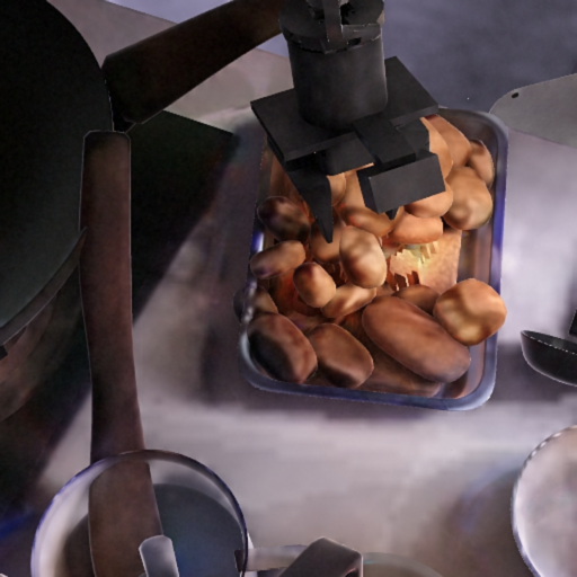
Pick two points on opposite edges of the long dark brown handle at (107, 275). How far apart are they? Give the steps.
Real size ~ 20.1 cm
Edges: (100, 131), (117, 453)
Size in the image = sqrt((117 - 100)**2 + (453 - 131)**2) = 322 px
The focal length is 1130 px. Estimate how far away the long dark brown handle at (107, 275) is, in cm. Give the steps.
Depth = focal length * real size / size in the image = 1130 * 20.1 / 322 = 70.5 cm
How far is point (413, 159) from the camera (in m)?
0.64
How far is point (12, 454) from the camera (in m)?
0.78
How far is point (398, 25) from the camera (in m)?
2.20
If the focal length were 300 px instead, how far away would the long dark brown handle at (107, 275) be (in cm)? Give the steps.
Depth = focal length * real size / size in the image = 300 * 20.1 / 322 = 18.7 cm
